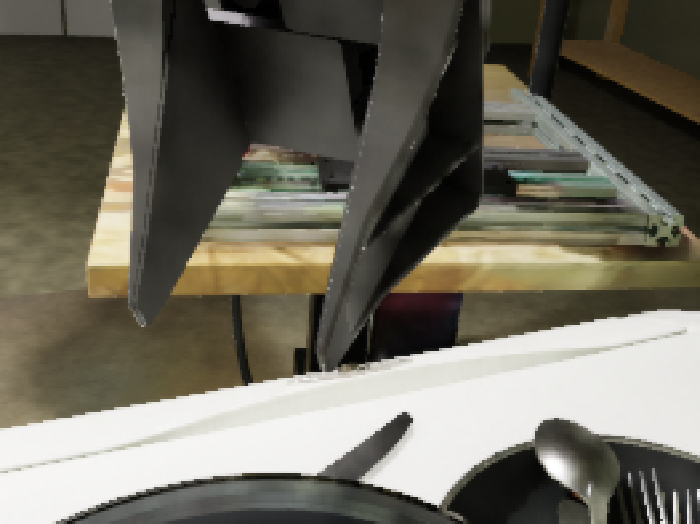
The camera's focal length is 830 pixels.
**Of point column 57, row 402 and the silver knife at pixel column 339, row 469, which one is farther from the camera?**
That's point column 57, row 402.

**i need the depth for point column 278, row 442**
Point column 278, row 442 sits about 459 millimetres away.

**distance from camera to point column 171, row 251?**
Around 252 millimetres.

**Let me know the depth of point column 347, row 320.**
It's 227 millimetres away.

**Say whether point column 110, row 490 sits closer to the lens than point column 411, row 400 does.**
yes

**Camera-to-point column 107, row 402 range?**
That's 1911 millimetres.

**Using depth, how far is point column 347, row 320 from the silver knife at pixel column 339, row 469?**
Around 229 millimetres, point to point.

